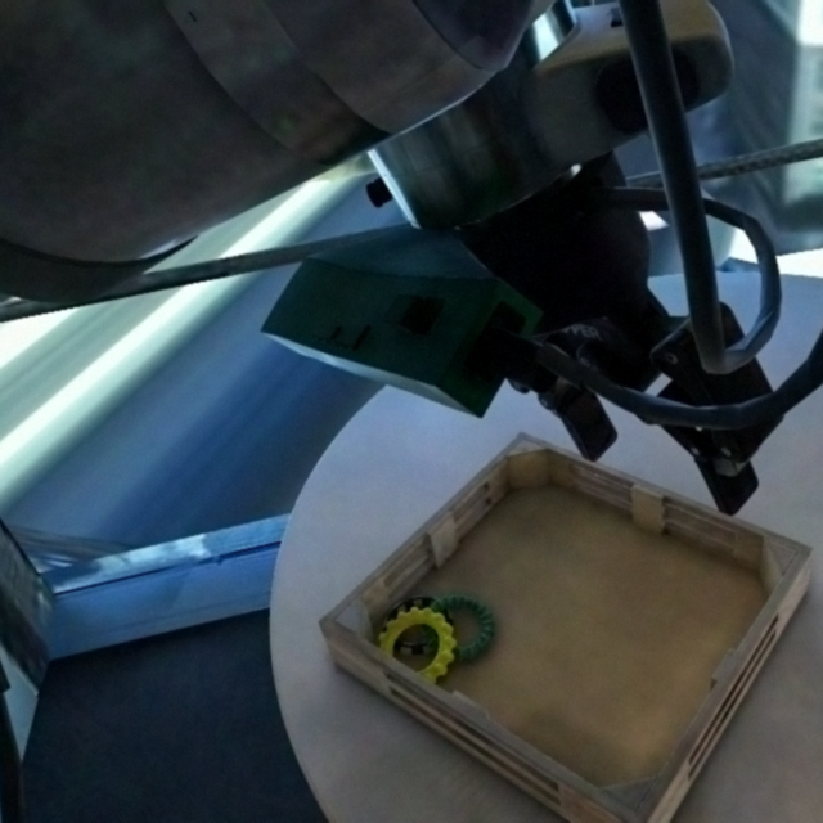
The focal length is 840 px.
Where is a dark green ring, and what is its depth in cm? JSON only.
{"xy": [484, 614], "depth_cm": 72.9}
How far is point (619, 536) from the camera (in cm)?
79.6
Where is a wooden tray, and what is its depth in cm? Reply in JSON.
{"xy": [597, 605], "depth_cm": 73.6}
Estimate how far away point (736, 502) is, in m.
0.368
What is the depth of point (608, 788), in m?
0.557
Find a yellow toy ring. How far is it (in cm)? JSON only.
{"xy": [435, 670], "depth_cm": 68.1}
